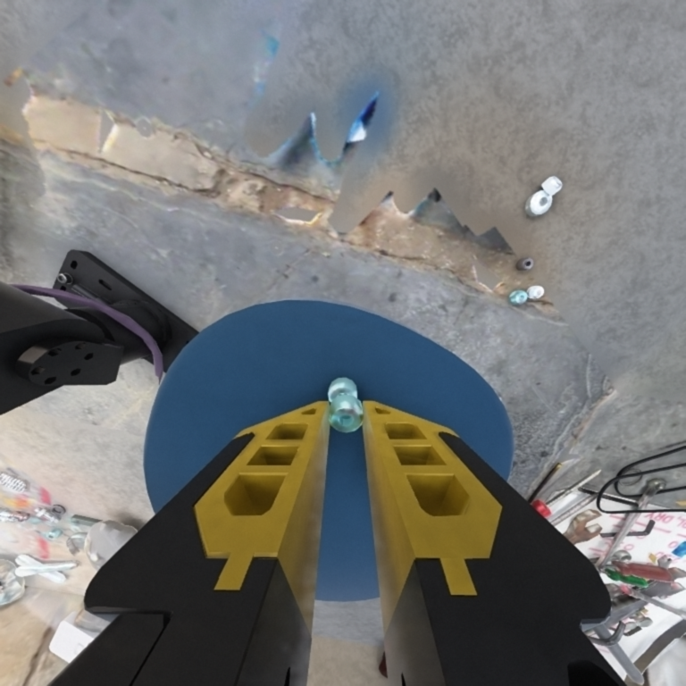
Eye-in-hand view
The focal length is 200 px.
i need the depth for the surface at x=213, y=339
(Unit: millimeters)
Around 107 mm.
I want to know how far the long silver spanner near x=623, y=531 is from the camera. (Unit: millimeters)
I'd estimate 344 mm.
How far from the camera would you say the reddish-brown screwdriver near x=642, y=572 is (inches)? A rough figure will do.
Maybe 14 in.
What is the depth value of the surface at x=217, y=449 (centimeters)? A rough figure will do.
It's 13 cm away.
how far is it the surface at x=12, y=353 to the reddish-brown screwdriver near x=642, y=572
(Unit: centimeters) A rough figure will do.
88 cm
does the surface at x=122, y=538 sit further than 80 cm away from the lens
No
